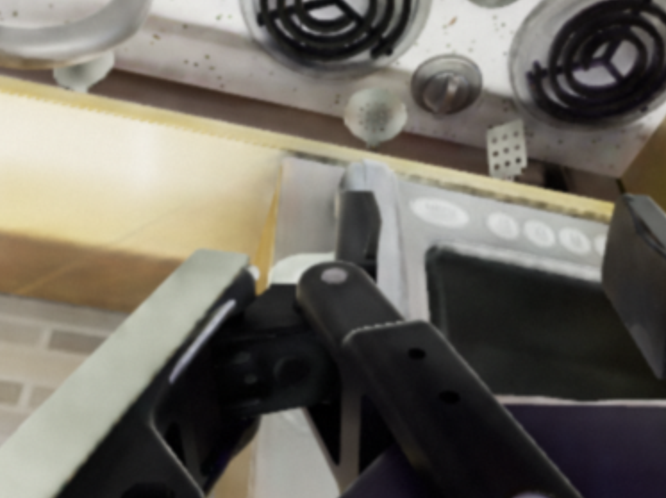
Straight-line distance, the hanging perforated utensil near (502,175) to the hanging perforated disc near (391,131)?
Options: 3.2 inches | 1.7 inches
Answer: 3.2 inches
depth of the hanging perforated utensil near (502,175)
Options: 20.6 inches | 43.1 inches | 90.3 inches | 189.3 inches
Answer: 20.6 inches
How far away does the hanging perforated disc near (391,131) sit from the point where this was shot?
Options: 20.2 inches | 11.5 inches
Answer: 20.2 inches
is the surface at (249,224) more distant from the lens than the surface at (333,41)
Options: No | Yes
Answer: No
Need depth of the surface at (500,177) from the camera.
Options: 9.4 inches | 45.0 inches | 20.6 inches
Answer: 20.6 inches
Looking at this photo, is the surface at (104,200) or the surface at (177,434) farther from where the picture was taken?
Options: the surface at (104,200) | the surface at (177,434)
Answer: the surface at (104,200)
